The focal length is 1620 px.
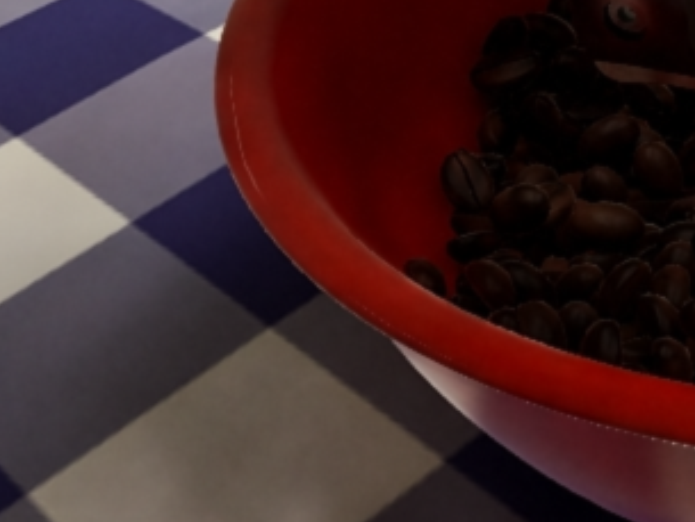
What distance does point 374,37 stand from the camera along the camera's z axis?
231 millimetres

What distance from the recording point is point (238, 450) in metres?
0.227

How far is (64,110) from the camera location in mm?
305

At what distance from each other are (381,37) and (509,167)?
2.7 centimetres

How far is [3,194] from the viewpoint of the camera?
0.941 feet

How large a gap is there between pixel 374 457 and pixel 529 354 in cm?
7.5

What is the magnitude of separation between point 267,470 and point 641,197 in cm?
6.7

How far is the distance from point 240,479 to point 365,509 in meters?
0.019

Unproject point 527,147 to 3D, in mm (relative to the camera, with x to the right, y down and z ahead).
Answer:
(27, -17, 244)

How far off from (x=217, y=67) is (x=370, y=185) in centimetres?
3.1

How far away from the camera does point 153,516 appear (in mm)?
220

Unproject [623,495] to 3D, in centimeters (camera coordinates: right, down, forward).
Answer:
(2.8, 2.4, 16.8)

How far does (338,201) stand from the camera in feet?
0.665

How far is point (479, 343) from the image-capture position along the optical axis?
0.151m

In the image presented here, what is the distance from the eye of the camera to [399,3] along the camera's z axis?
0.777 feet

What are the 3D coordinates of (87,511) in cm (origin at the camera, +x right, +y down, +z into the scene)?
(-3.5, 3.4, 22.3)

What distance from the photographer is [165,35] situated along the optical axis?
0.321m
